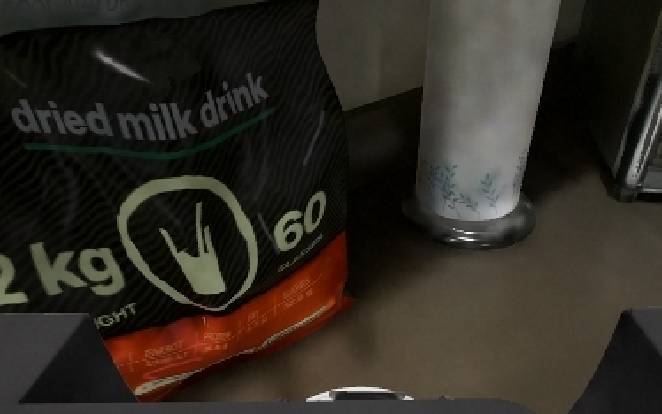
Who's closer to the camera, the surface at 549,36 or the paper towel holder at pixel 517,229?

surface at 549,36

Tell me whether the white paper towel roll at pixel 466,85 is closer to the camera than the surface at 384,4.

Yep.

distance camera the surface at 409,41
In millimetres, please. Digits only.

661

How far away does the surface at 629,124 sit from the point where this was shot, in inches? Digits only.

23.8

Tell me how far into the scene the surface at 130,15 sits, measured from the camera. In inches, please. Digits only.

12.9

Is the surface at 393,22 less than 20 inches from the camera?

Nope.

